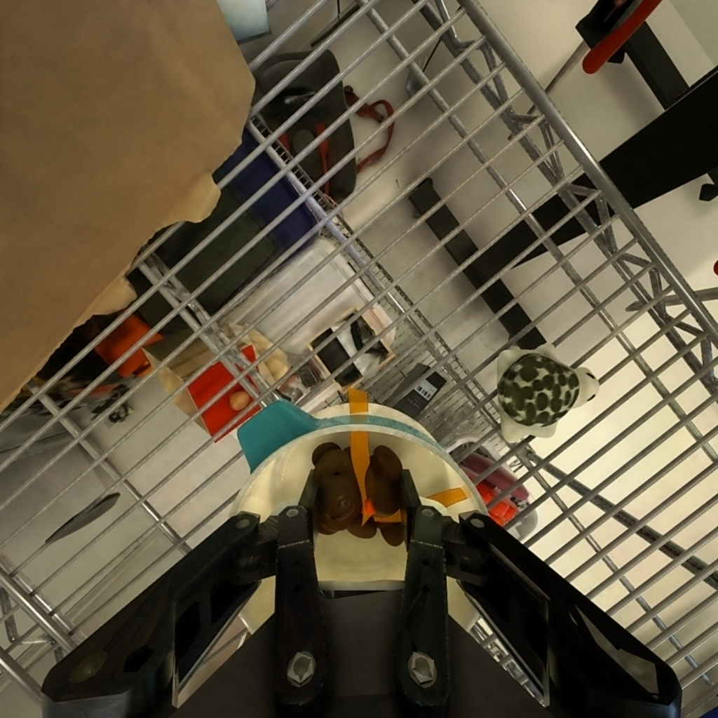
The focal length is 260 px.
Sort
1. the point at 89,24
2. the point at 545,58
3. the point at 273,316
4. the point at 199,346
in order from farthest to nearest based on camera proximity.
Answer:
the point at 545,58
the point at 273,316
the point at 199,346
the point at 89,24

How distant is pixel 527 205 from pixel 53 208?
1.098 meters

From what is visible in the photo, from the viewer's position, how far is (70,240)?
149mm

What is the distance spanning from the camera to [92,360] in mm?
700

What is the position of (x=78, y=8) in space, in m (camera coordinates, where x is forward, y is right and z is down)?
(0.101, -0.109, -0.137)

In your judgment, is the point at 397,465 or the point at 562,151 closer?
the point at 397,465

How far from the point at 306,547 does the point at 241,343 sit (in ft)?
1.050

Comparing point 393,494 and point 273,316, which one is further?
point 273,316

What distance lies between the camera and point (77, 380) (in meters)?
0.704

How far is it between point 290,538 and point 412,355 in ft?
2.701

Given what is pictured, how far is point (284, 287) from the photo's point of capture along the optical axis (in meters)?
0.581

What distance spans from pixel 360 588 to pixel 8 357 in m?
0.243

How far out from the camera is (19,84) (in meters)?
0.108

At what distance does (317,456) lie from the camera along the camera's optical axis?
0.151 meters

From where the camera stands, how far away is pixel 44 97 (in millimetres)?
114

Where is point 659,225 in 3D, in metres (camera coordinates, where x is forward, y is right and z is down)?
(0.855, 0.994, -0.442)

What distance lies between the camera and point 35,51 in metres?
0.104

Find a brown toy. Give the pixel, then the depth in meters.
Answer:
(354, 493), 0.130 meters
